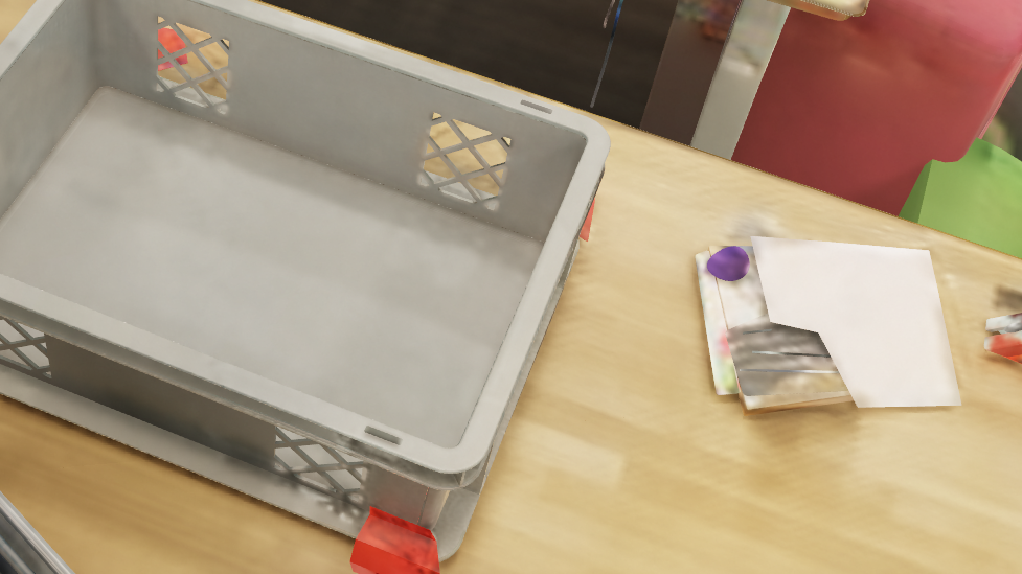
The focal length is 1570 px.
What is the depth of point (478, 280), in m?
1.096
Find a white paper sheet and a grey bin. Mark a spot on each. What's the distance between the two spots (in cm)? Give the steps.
White paper sheet: pixel (860, 321), depth ≈ 108.3 cm
Grey bin: pixel (377, 345), depth ≈ 105.4 cm
Gap in the image plane ≈ 33.3 cm
Depth gap = 108.3 - 105.4 = 2.9 cm
Total distance = sqrt(gap in the image plane^2 + depth gap^2) = sqrt(33.3^2 + 2.9^2) = 33.4 cm
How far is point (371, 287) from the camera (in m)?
1.085
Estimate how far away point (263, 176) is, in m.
1.143
